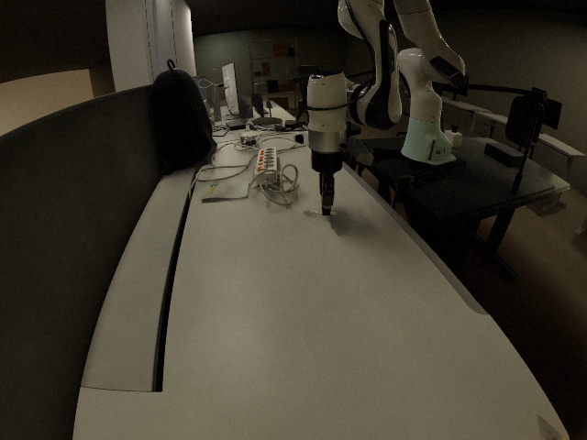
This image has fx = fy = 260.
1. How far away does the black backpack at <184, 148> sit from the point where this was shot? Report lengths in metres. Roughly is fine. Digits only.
0.96
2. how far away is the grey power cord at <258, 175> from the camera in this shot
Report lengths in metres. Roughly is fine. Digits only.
0.72
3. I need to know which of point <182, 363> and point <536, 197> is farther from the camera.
point <536, 197>
